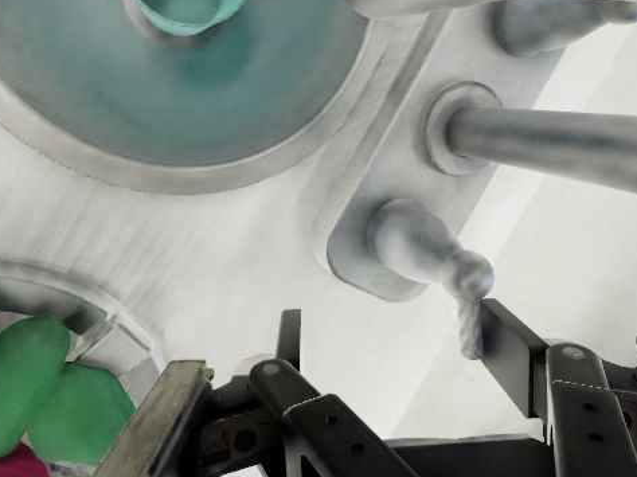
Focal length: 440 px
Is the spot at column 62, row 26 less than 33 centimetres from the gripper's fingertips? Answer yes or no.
yes
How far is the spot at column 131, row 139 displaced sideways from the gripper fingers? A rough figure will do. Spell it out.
ten centimetres to the left
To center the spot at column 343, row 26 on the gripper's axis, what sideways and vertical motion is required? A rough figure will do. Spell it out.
one centimetre to the left, eleven centimetres up
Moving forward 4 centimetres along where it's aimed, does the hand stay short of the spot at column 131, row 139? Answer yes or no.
no
